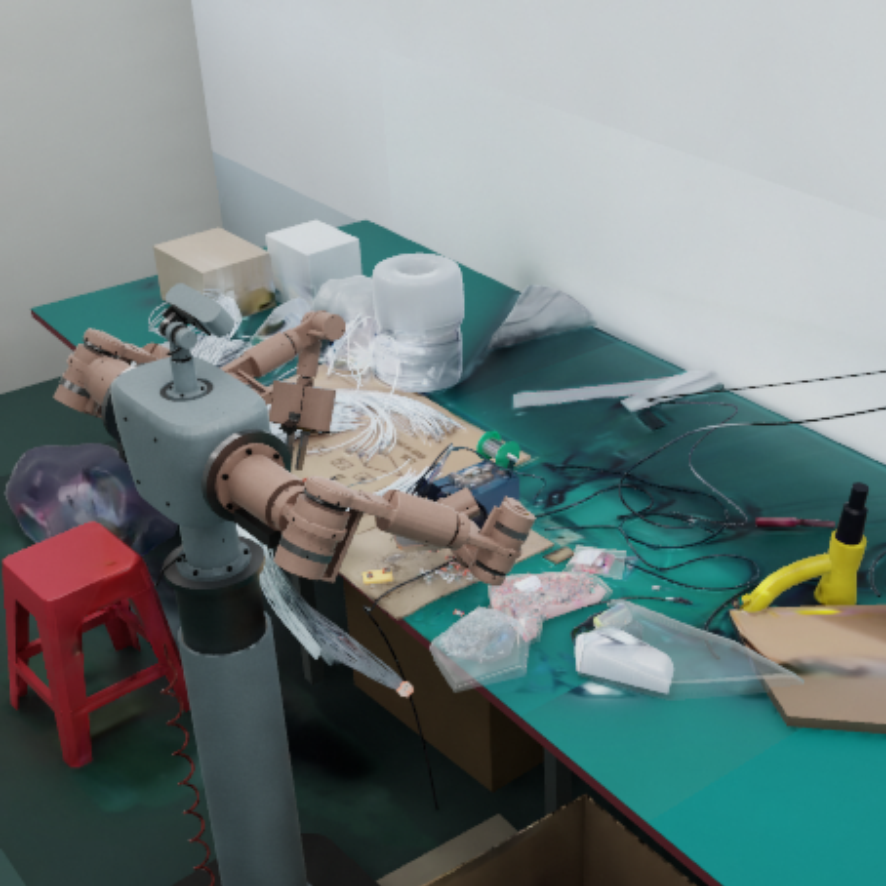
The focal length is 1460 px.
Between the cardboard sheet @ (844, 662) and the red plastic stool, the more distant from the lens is the red plastic stool.
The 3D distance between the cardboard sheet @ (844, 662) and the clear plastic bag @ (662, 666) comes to 36 centimeters.
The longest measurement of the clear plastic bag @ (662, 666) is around 37 centimeters.
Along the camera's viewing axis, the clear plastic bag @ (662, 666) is 276 centimeters out.
